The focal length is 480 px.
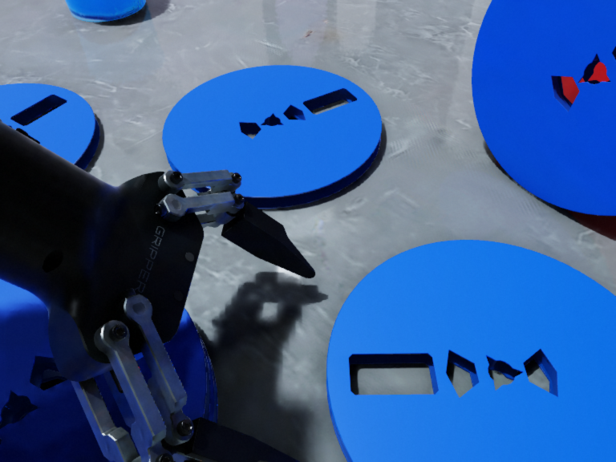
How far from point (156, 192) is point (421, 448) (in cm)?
16.7

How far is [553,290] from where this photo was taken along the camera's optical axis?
274 mm

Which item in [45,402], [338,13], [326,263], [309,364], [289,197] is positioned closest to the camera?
[45,402]

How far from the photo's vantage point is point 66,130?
0.39m

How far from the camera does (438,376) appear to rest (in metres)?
0.24

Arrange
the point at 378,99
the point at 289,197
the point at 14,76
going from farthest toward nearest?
1. the point at 14,76
2. the point at 378,99
3. the point at 289,197

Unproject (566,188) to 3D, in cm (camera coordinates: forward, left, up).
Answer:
(32.0, -17.4, 2.8)

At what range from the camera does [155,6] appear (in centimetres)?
57.0

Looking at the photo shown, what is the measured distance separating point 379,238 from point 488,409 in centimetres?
12.7

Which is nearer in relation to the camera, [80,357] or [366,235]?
[80,357]

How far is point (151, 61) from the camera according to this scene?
0.48 m

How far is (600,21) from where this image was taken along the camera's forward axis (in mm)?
277

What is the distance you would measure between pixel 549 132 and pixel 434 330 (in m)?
0.16

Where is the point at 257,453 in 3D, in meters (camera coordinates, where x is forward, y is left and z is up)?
(0.189, 0.020, -0.088)

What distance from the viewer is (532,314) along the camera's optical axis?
265 millimetres

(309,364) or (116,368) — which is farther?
(309,364)

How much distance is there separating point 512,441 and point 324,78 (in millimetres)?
327

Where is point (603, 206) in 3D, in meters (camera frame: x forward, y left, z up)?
(0.304, -0.188, 0.016)

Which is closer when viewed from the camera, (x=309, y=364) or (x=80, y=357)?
(x=80, y=357)

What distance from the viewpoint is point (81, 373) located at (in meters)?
0.17

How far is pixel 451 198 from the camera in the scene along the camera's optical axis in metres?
0.34

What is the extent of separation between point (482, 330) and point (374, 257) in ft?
0.27

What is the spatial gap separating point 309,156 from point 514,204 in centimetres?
15.2
